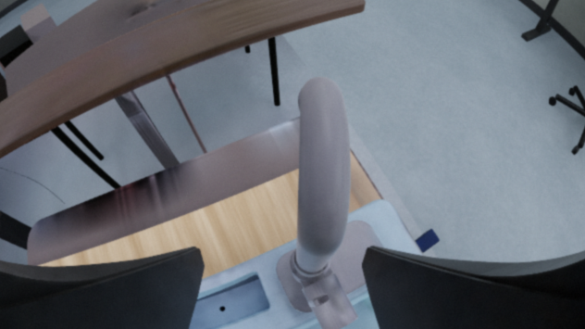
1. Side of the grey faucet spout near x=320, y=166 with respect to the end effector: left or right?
right
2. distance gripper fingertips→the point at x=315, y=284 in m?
0.088 m
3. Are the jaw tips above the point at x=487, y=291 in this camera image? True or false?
true
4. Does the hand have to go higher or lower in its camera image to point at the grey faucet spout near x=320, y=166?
up
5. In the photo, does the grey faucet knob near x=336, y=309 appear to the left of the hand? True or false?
false
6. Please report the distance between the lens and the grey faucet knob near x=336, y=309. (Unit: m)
0.155 m
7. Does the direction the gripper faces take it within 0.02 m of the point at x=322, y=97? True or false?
false
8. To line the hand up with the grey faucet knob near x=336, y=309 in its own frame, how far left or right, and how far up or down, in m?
right: 0.035 m, down: 0.084 m
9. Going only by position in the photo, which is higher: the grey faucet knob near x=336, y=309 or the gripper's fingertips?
the gripper's fingertips
